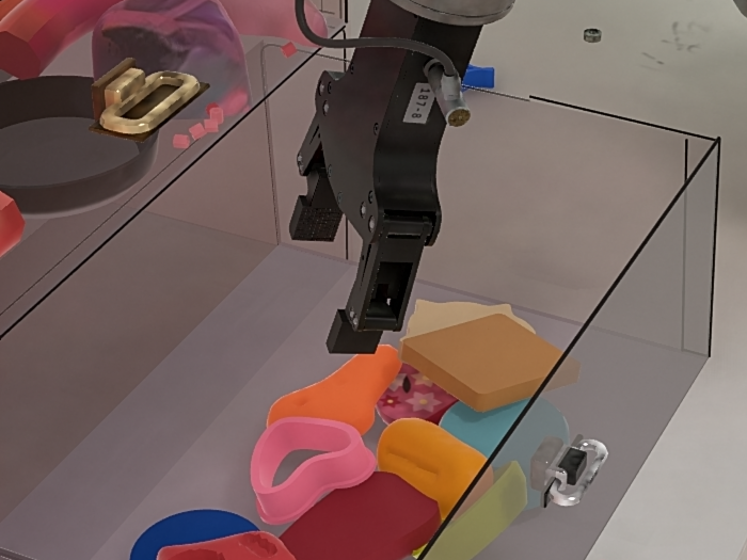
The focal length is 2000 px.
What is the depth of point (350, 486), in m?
0.774
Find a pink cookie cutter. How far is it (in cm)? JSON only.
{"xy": [279, 501], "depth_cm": 76.3}
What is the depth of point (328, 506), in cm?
76.5
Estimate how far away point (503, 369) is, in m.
0.805
